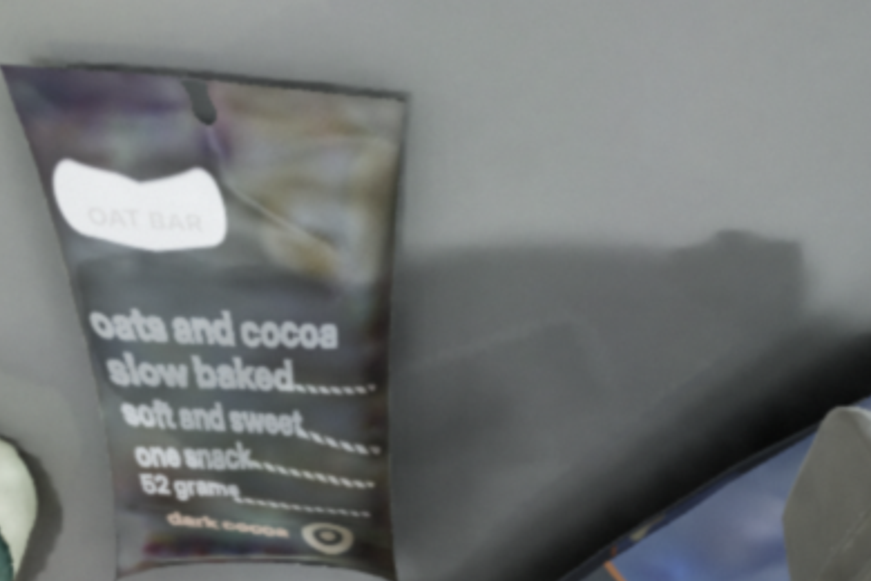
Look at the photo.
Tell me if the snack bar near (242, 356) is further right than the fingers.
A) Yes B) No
B)

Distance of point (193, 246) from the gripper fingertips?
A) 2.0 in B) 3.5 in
A)

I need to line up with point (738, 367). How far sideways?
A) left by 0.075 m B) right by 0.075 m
B)

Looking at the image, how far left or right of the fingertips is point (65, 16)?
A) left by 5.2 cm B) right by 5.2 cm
A)

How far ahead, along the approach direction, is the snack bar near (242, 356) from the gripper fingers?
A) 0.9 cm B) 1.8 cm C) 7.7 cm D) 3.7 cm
D)

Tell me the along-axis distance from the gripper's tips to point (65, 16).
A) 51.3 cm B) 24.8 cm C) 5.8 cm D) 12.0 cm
C)

